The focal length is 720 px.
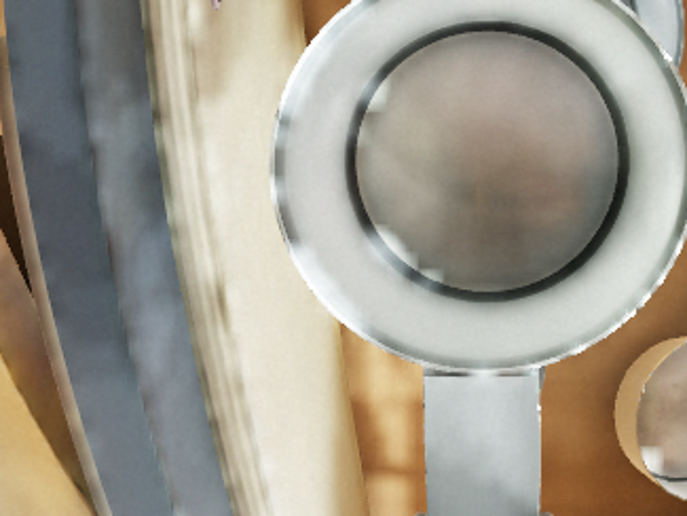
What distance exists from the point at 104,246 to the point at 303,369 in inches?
3.65

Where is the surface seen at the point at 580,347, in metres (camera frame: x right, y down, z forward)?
(0.035, 0.013, 0.101)

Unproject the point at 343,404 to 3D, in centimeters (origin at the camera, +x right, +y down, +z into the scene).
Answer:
(0.0, 5.4, 26.2)

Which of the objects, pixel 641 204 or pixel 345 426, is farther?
pixel 345 426

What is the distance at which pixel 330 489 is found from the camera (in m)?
0.237

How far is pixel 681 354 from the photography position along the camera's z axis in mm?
232

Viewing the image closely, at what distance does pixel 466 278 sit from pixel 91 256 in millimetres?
78

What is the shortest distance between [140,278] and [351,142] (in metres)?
0.058

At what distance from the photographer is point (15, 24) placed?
0.140 meters

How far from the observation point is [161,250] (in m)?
0.168

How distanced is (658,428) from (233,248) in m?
0.159

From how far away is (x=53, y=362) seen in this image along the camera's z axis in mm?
198

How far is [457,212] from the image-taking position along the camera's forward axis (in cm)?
13.3

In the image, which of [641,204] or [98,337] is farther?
[98,337]

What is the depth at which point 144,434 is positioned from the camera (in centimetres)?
15.6

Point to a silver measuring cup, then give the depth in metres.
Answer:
[415, 208], 0.134 metres

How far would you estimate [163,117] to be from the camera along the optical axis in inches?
6.53
